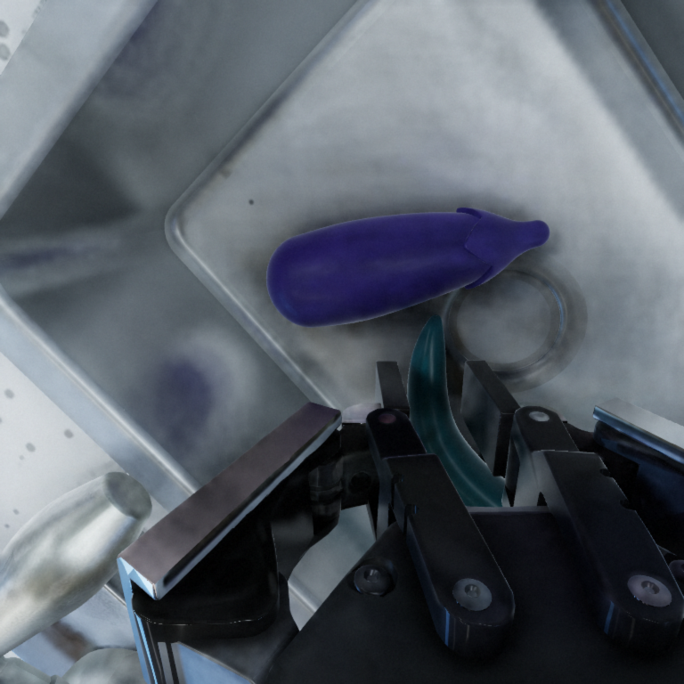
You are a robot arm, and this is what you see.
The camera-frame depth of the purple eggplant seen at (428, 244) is 13.6 cm.
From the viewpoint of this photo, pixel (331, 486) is 11.8 cm away.
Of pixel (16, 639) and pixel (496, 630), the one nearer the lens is pixel (496, 630).
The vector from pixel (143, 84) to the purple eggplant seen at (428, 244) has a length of 7.9 cm.
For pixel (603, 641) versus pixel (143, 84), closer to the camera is pixel (603, 641).
